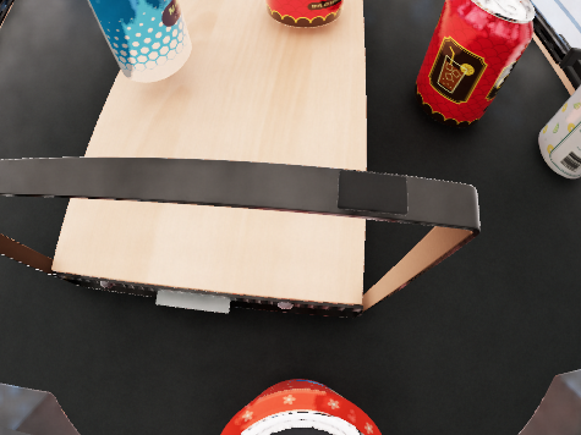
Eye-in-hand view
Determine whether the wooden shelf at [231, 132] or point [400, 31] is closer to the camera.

wooden shelf at [231, 132]

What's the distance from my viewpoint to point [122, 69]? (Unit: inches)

8.8

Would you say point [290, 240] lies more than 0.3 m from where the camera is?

Nope

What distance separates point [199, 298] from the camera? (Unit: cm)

20.9

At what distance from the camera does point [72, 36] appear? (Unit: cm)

36.2

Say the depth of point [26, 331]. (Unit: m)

0.232

